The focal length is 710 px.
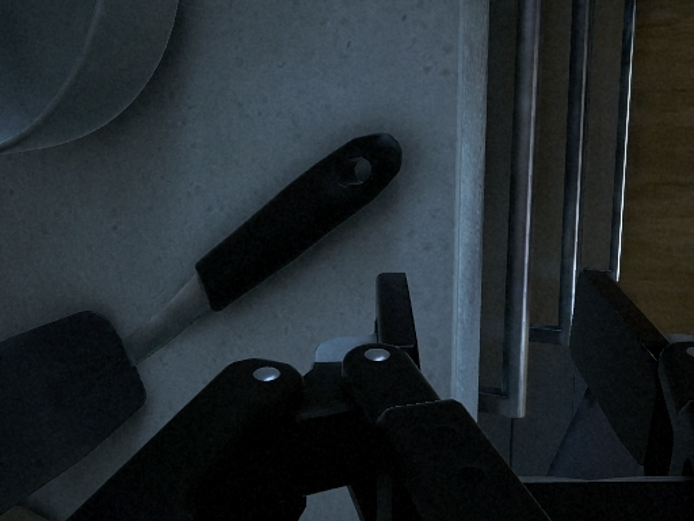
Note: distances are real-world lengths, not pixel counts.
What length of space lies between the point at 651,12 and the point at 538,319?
0.699m

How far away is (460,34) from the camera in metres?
0.278

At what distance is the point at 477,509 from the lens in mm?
77

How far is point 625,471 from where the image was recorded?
71.2cm

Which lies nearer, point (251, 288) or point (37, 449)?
point (251, 288)

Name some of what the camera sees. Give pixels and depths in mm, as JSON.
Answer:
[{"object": "black spatula", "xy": [49, 407], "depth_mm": 371}]

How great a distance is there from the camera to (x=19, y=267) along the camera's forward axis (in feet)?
1.333

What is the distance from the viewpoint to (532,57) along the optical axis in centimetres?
34.2

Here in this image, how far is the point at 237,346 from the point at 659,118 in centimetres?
92.5

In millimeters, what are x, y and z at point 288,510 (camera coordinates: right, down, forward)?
(-10, 41, 117)

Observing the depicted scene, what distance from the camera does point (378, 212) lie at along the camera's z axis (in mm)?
304

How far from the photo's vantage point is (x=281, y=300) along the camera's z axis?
0.331m

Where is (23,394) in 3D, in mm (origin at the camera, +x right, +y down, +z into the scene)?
(-169, 70, 371)

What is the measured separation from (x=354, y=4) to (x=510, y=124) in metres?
0.183

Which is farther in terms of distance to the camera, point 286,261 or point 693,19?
point 693,19

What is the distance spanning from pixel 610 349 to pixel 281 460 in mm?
71

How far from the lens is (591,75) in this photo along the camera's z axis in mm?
745

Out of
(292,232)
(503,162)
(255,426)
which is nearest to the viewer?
(255,426)
